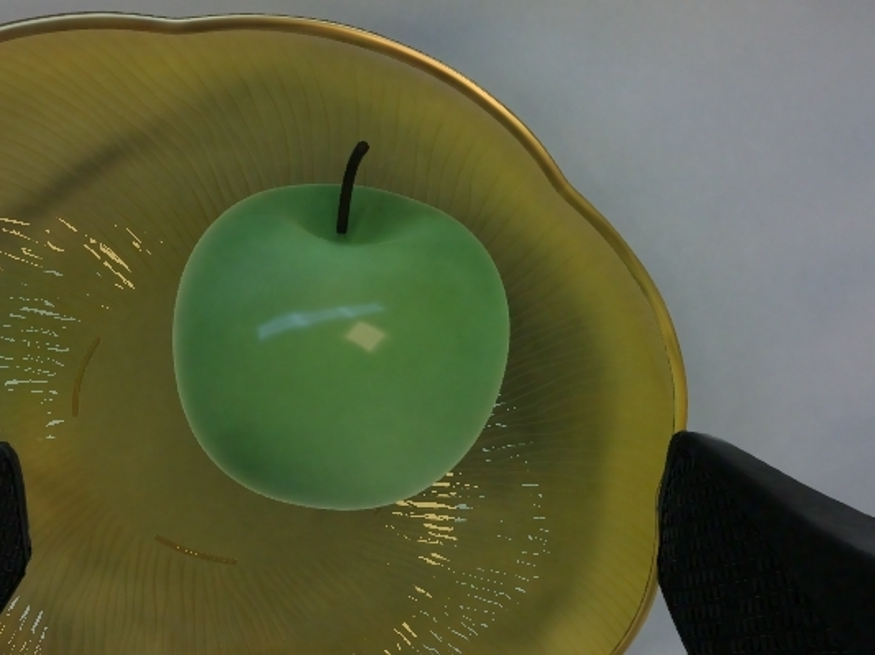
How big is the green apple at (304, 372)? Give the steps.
Physical size: about 7.3 cm
Opposite edges: (215, 462), (457, 220)
Apparent size = sqrt((457 - 215)^2 + (462 - 220)^2) = 342 px
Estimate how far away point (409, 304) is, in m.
0.157
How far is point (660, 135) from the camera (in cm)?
22.0
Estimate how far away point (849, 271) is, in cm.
23.6
